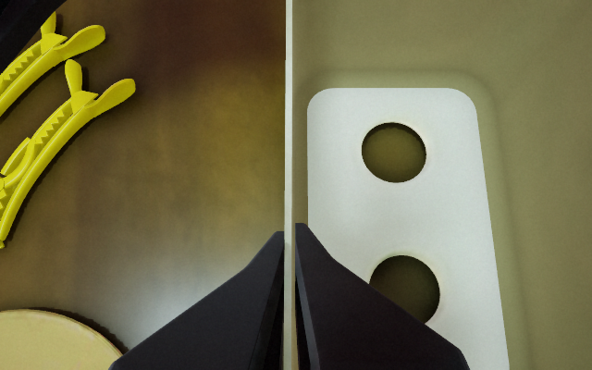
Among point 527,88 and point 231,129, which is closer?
point 527,88

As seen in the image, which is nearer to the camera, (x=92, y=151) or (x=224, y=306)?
(x=224, y=306)

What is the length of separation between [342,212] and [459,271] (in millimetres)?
61

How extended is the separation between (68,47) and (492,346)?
266 mm

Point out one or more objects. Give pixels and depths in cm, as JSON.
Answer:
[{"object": "yellow hair clip", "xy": [58, 124], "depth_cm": 23.4}]

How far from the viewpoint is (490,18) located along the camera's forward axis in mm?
185

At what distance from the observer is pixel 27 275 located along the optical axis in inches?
8.53

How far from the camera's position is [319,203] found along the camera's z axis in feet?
0.691

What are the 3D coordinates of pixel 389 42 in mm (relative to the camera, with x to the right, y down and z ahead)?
(44, -67, 201)

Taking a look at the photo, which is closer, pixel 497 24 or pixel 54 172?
pixel 497 24

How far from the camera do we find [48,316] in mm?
202

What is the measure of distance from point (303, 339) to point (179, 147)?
15.4 cm

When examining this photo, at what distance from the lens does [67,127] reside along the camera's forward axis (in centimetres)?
22.7

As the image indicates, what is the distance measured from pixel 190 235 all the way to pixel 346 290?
159mm

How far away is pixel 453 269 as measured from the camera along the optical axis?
0.662ft

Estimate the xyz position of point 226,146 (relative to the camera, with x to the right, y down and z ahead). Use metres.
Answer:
(-0.038, -0.021, 0.235)

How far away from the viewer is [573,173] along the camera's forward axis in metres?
0.156

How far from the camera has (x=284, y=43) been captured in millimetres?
252
